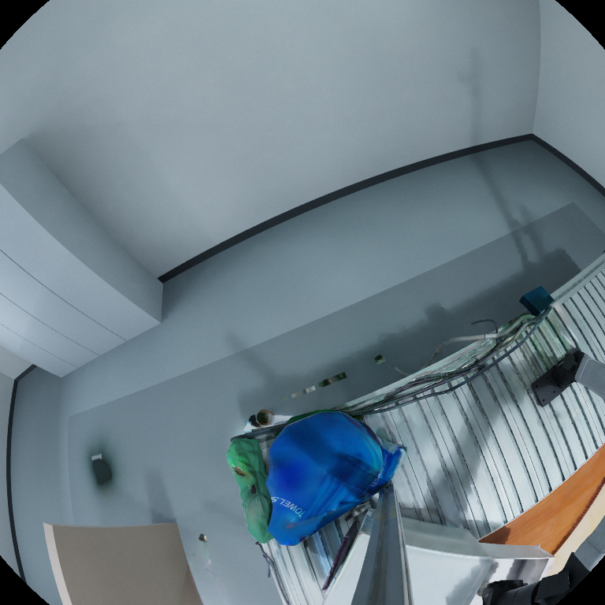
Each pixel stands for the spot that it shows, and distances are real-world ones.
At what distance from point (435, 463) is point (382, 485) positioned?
0.136 m

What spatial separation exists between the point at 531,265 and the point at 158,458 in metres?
2.773

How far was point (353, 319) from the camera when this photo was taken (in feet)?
5.103

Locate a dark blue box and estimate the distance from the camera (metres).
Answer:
(531,301), 0.544 metres

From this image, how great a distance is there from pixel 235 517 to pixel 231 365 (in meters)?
0.935

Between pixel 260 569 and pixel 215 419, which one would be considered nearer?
pixel 260 569

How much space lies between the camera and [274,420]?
1.382 m

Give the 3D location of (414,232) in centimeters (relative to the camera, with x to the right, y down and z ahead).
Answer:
(78.1, -48.5, 173.9)

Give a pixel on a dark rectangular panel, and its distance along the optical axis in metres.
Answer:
[343,546], 0.307 metres

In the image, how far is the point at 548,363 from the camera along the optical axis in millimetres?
481

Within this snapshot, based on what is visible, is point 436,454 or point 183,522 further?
point 183,522

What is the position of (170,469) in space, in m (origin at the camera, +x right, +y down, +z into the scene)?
(-0.846, 1.068, 1.371)

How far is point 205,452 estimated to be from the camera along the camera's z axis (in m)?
1.380

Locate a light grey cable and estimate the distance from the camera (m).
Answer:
[474,338], 0.587 m

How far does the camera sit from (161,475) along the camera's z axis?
1359mm

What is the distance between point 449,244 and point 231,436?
182.2 centimetres

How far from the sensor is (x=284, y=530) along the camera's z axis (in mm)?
421

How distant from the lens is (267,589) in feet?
2.792

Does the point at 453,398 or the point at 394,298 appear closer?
the point at 453,398

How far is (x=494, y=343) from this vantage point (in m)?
0.565
